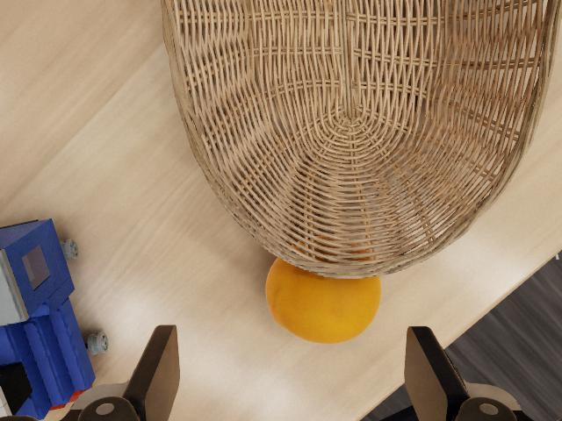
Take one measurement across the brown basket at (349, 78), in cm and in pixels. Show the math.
True span ≈ 14.6 cm
Edges: (187, 139), (533, 139)
Apparent span = 533 − 187 = 346 px
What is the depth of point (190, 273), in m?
0.270
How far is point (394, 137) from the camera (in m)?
0.258
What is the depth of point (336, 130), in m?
0.253
